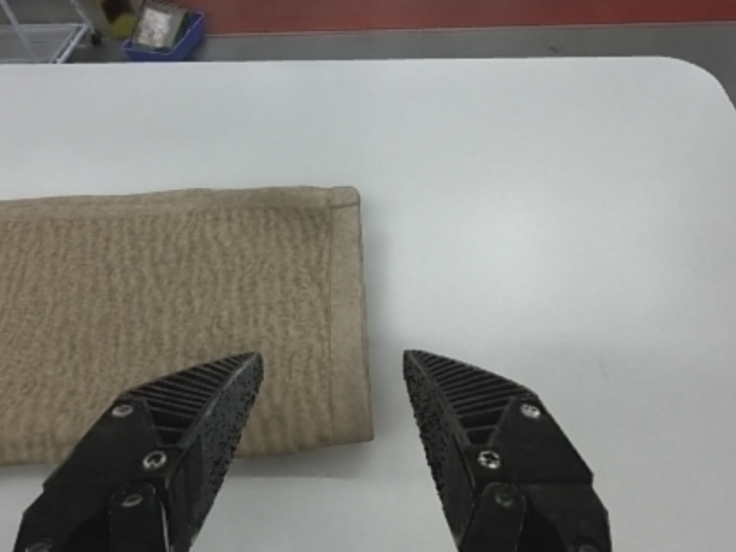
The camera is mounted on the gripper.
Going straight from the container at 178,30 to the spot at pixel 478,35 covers 118cm.
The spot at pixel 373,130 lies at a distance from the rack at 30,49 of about 179cm.
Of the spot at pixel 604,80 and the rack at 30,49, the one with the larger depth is the rack at 30,49.
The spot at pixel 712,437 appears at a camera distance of 21cm.
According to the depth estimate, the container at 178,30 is 174cm from the camera.
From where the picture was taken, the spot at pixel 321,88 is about 36cm away.
